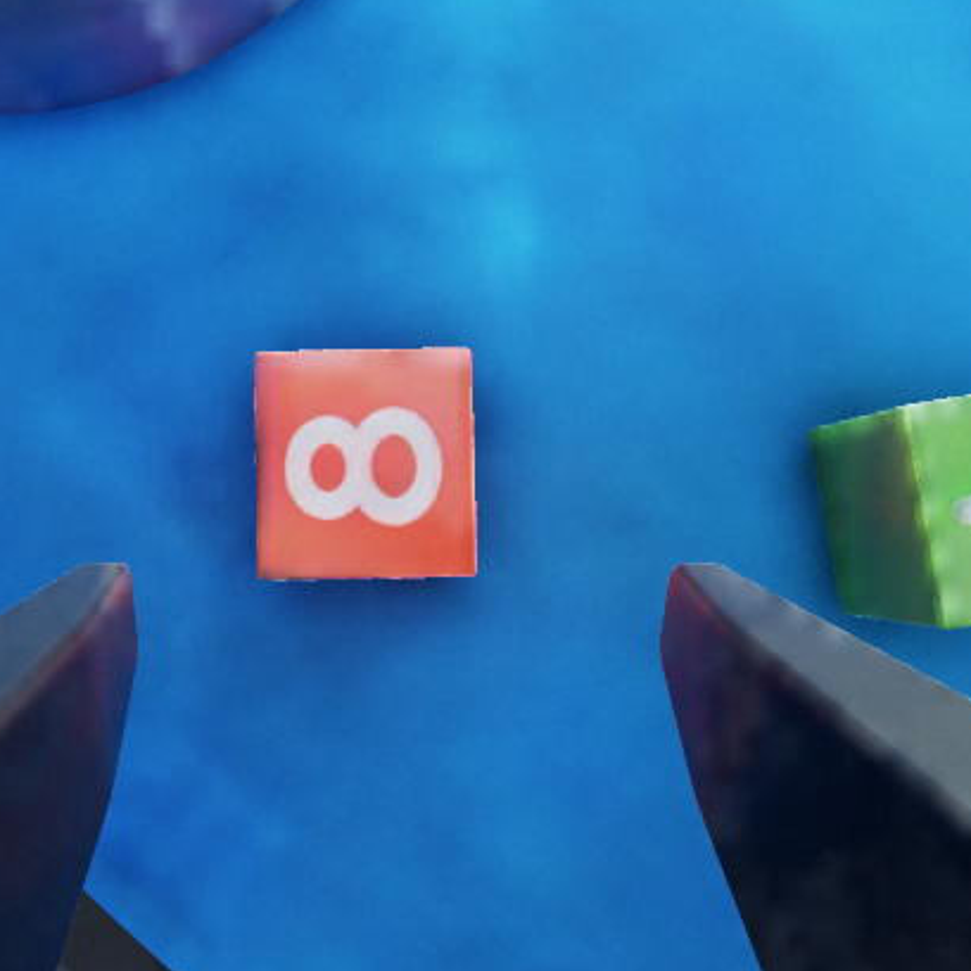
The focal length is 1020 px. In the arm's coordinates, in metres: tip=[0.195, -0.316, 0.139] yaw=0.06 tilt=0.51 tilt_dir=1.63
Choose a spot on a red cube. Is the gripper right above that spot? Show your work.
Red cube: at (392, 471)
Going straight down, the gripper lands at: (382, 585)
Offset right in the picture ≈ 0.001 m
Offset up in the picture ≈ 0.016 m
Picture right, in the arm's axes = (cos(yaw), sin(yaw)) = (cos(0.06), sin(0.06)) = (0.998, 0.060)
Picture up, in the arm's axes = (-sin(yaw), cos(yaw)) = (-0.060, 0.998)
Move = offset right × picture right + offset up × picture up = 0.001 × (0.998, 0.060) + 0.016 × (-0.060, 0.998) = (0.000, 0.016) m
New position = tip + move = (0.195, -0.316) + (0.000, 0.016) = (0.195, -0.300) m
Length of the move = √(0.000² + 0.016²) = 0.016 m
Lined up (within 0.02 m)? 0.016 < 0.02, so yes
